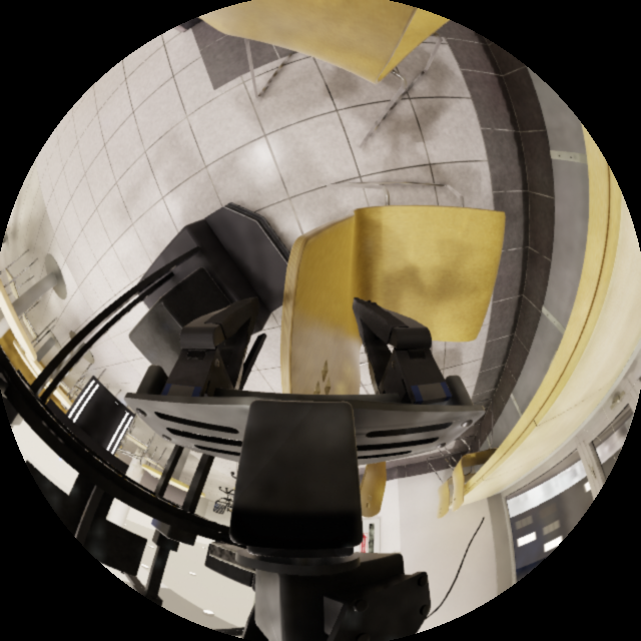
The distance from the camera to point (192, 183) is 0.786m.
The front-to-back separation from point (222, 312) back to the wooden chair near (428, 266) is 0.395m.
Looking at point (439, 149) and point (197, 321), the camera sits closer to point (197, 321).
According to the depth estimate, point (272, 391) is 1.575m from the camera.
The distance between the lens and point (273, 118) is 0.625m.
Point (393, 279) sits 0.546m from the camera.
